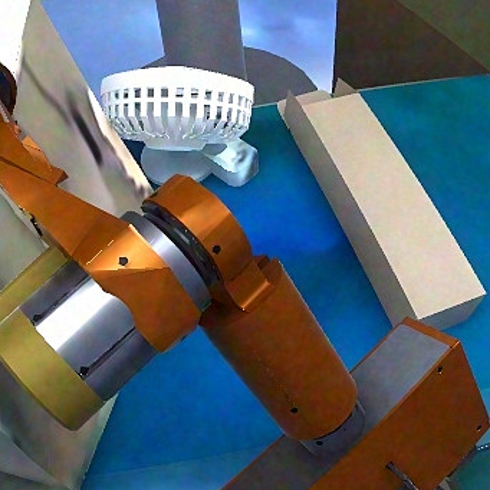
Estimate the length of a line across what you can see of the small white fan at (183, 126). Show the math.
Real span ≈ 12.3 cm
Edge pixels: (112, 126), (248, 126)
Apparent span = 248 − 112 = 136 px
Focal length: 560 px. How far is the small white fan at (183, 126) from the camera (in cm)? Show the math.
Distance = focal length × real span ÷ apparent span = 560 × 12.3 ÷ 136 = 50.6 cm
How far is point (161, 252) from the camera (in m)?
0.192
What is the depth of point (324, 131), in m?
0.542
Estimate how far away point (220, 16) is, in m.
1.011
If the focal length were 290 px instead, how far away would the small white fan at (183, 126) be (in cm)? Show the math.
Distance = focal length × real span ÷ apparent span = 290 × 12.3 ÷ 136 = 26.2 cm
